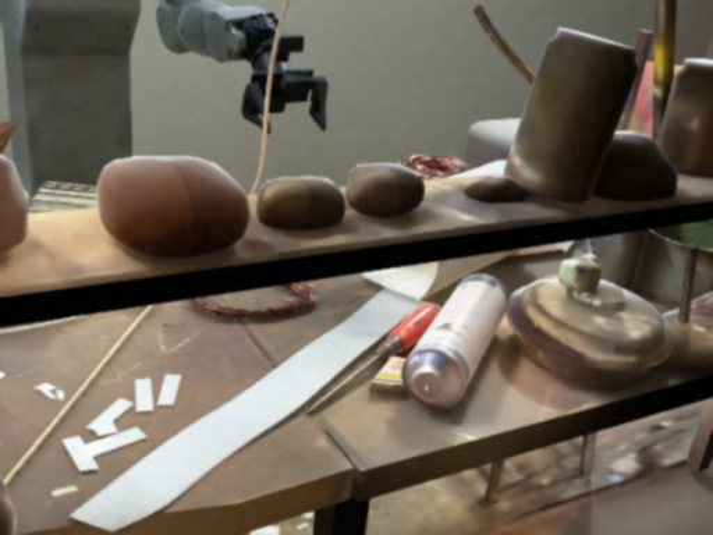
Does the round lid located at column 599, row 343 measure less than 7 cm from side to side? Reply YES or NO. NO
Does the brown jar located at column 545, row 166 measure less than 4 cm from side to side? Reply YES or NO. NO
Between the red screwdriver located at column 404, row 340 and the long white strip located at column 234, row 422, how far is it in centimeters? 22.9 cm
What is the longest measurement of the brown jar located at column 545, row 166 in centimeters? 13.8 cm
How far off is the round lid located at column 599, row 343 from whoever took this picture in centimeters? 86.3 cm
